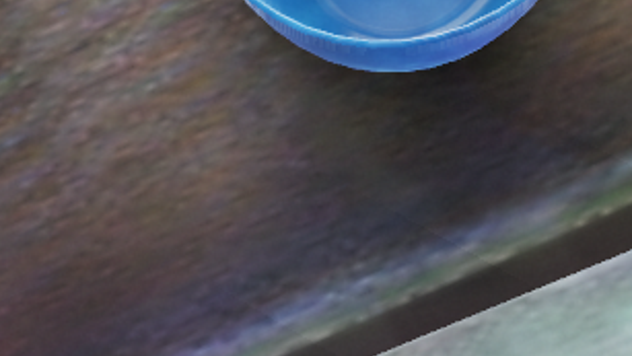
Pixel 143,258 has a depth from the camera of 273 mm.
The depth of pixel 54,161 is 281 mm.
Pixel 97,285 appears at a camera distance of 272 mm.
Pixel 7,159 has a depth from the camera of 283 mm.
The camera sees pixel 447,227 at a depth of 267 mm.
The depth of pixel 431,192 is 269 mm.
The distance from the camera to pixel 73,93 is 285 mm.
